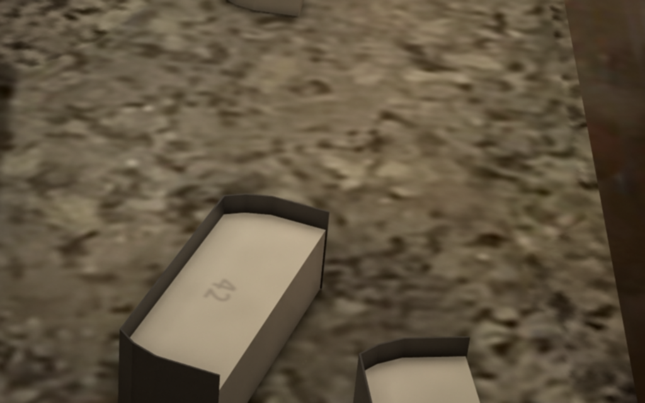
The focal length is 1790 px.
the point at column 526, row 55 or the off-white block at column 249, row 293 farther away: point at column 526, row 55
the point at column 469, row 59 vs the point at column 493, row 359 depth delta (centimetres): 12.1
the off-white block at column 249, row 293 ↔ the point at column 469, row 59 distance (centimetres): 16.4
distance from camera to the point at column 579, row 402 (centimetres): 41.6
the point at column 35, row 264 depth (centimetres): 44.4
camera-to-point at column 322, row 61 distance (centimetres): 53.9
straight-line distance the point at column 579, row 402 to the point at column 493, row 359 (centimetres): 2.4
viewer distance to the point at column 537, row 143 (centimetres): 51.0
